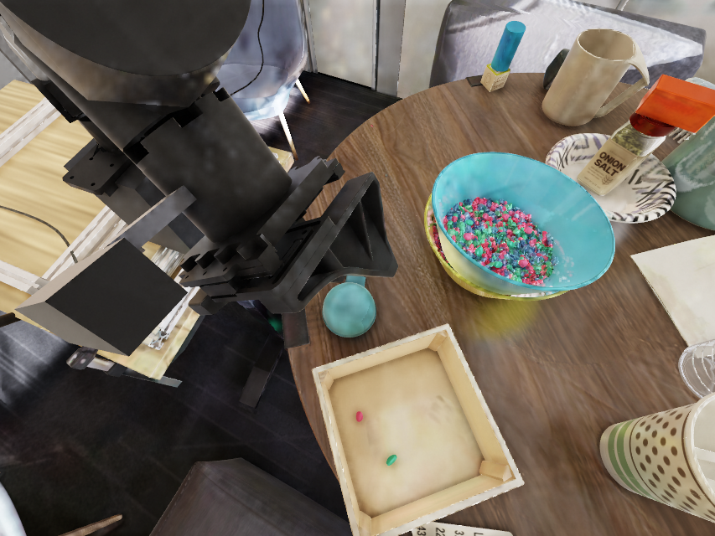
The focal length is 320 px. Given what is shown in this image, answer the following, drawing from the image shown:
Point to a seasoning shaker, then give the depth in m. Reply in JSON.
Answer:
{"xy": [616, 159], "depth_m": 0.396}

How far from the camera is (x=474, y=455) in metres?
0.30

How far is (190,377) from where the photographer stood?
133.2 centimetres

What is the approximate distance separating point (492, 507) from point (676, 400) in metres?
0.22

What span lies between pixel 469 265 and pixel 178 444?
1385mm

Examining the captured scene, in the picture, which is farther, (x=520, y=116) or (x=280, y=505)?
(x=280, y=505)

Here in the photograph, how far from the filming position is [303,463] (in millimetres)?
1179

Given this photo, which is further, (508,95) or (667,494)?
(508,95)

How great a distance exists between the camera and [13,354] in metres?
1.39

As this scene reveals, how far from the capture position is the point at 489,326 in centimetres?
36.3

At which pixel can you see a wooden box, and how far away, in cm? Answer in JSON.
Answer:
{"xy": [445, 440], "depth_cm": 30.6}

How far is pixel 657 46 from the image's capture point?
116.0cm

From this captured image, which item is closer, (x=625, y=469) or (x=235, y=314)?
(x=625, y=469)

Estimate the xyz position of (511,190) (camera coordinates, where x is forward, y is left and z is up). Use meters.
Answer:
(0.381, -0.181, 0.091)

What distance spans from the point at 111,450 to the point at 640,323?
1.63 metres

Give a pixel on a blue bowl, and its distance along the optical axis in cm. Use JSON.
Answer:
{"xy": [525, 180], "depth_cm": 37.2}

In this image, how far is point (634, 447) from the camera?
0.26m

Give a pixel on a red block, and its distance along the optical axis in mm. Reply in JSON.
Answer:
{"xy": [694, 105], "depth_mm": 326}

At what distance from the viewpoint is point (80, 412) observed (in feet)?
4.18

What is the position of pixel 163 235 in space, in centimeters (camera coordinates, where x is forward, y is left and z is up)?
(61.0, 37.0, 6.2)

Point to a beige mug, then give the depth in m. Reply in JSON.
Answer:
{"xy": [583, 100], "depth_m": 0.467}

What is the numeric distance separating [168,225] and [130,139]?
479mm
